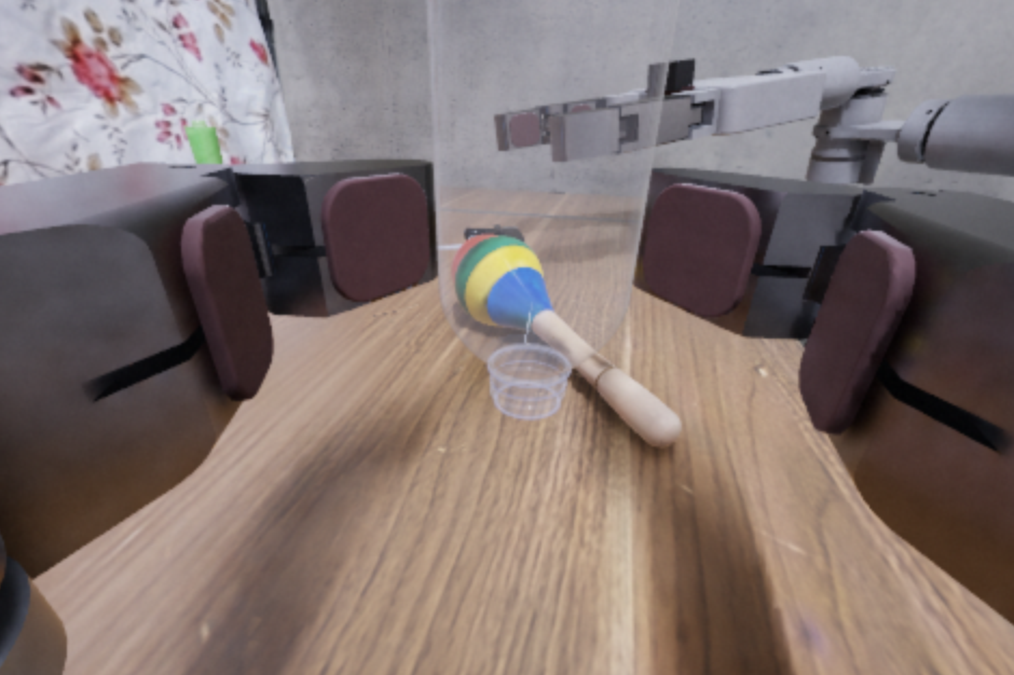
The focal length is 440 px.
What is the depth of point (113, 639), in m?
0.12
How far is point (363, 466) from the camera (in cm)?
18.0
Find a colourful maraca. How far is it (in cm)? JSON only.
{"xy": [607, 382], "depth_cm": 20.7}
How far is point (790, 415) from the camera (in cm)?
21.6
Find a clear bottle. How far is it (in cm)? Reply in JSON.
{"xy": [577, 141], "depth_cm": 9.5}
